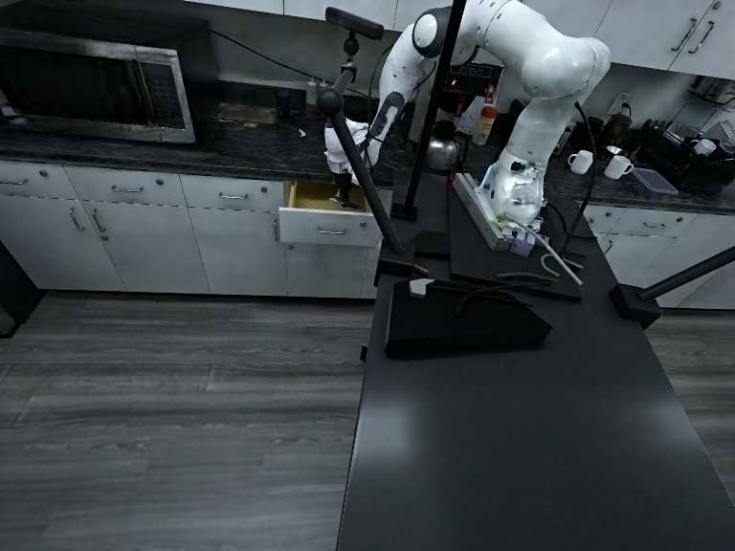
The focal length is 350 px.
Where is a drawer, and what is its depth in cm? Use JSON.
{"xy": [100, 178], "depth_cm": 137.3}
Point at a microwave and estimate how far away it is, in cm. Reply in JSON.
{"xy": [78, 54], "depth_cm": 117.6}
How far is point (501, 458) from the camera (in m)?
0.561
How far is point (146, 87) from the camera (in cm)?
126.1
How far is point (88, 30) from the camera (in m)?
1.213
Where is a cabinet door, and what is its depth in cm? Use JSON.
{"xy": [55, 227], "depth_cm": 151.5}
